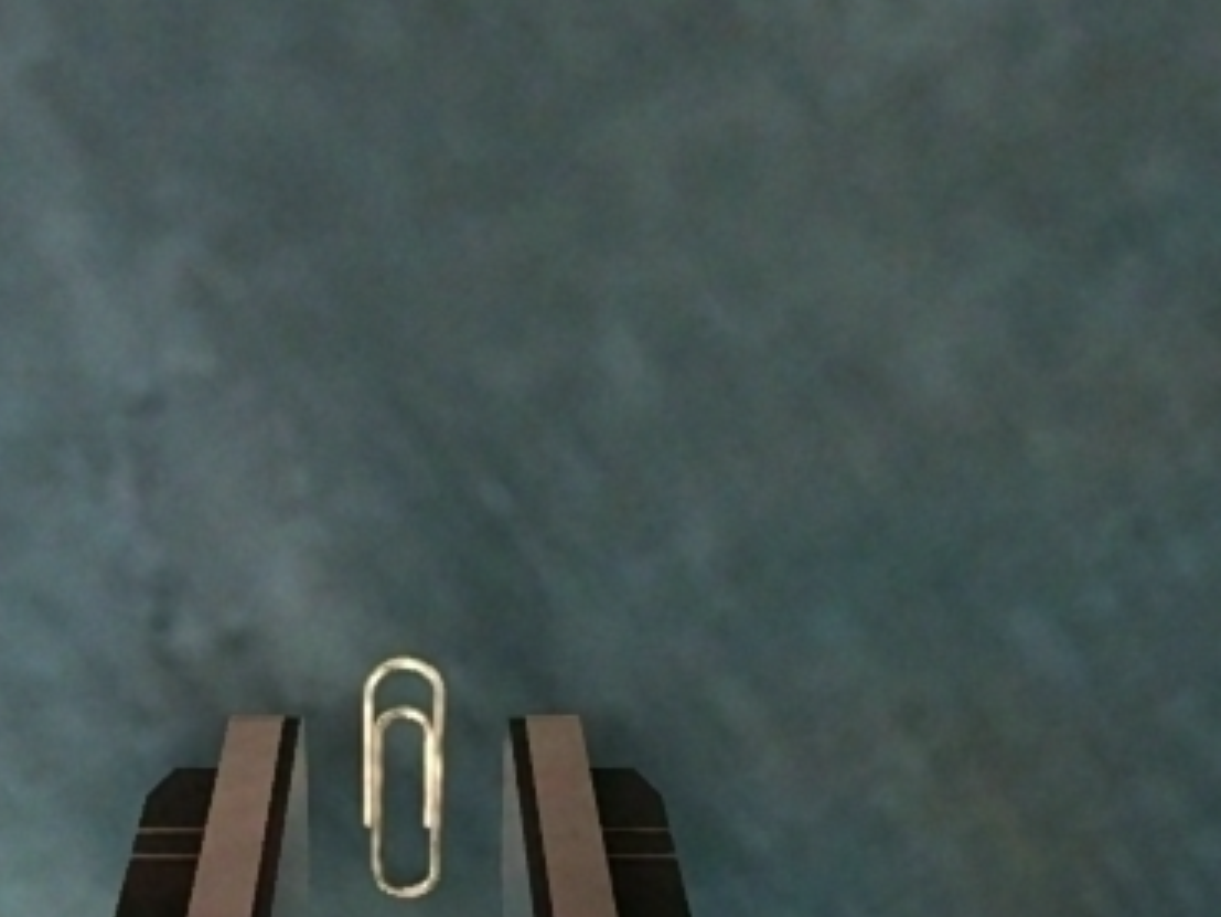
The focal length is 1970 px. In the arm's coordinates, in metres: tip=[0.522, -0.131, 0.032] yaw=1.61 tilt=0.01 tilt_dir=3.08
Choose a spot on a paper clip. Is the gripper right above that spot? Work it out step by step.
Paper clip: pixel (372, 729)
Where the gripper would land: (405, 753)
Gap right in the image ~ -0.004 m
Gap up in the image ~ 0.003 m
Image right, in the arm's axes = (cos(yaw), sin(yaw)) = (cos(1.61), sin(1.61)) = (-0.039, 0.999)
Image up, in the arm's axes = (-sin(yaw), cos(yaw)) = (-0.999, -0.039)
Move = gap right * image right + gap up * image up = -0.004 * (-0.039, 0.999) + 0.003 * (-0.999, -0.039) = (-0.003, -0.004) m
Goal = tip + move = (0.522, -0.131) + (-0.003, -0.004) = (0.519, -0.135) m
Distance to move = sqrt((-0.003)**2 + (-0.004)**2) = 0.005 m
Lined up (within 0.02 m)? 0.005 < 0.02, so yes
